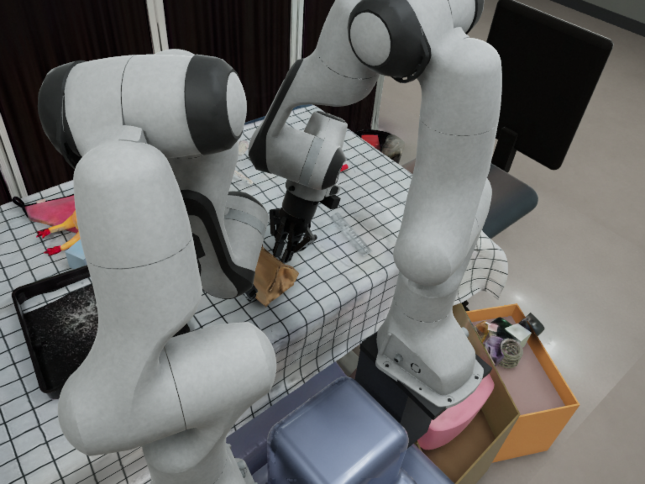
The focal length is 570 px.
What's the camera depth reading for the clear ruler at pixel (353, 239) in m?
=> Around 1.39 m.
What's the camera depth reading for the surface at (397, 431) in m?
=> Around 1.02 m.
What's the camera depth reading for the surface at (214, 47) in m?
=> Around 1.82 m.
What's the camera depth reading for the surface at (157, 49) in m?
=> Around 1.70 m.
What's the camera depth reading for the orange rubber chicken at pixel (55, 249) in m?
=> Around 1.30 m.
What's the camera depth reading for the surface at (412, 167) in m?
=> Around 2.03 m.
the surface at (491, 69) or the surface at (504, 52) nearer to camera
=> The surface at (491, 69), it seems.
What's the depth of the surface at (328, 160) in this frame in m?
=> The depth is 1.07 m.
